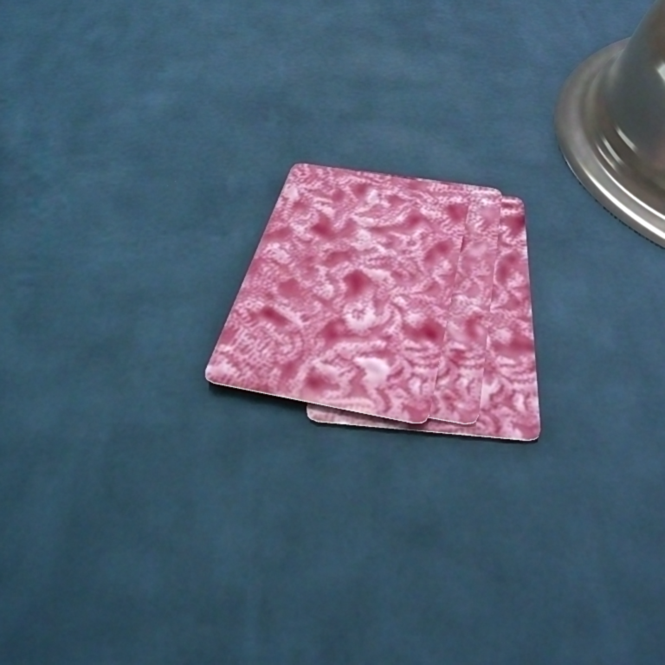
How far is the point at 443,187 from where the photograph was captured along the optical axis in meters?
0.229

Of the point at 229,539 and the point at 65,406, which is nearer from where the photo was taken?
the point at 229,539

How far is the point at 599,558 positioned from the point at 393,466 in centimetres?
4.9

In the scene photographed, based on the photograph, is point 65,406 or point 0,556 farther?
point 65,406

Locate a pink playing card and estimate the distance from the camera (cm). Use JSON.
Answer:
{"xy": [381, 274], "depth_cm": 20.7}

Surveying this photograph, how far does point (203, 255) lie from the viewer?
21.8 cm

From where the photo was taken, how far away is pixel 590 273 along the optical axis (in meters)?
0.213

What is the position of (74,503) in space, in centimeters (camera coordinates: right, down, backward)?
(-5.9, 3.9, -17.0)

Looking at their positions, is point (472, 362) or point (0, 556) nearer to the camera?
point (0, 556)

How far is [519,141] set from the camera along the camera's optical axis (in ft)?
0.822

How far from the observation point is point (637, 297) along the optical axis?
0.680 feet

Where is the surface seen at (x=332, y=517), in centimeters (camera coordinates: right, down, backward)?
(0.0, 4.1, -16.7)

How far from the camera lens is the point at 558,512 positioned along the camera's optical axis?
6.61 inches

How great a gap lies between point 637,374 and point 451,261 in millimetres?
57

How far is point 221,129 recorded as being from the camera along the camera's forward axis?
0.256 m

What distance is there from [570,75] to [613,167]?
2.16 inches

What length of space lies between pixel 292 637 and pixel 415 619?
0.083 ft

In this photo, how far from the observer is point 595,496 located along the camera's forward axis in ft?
0.558
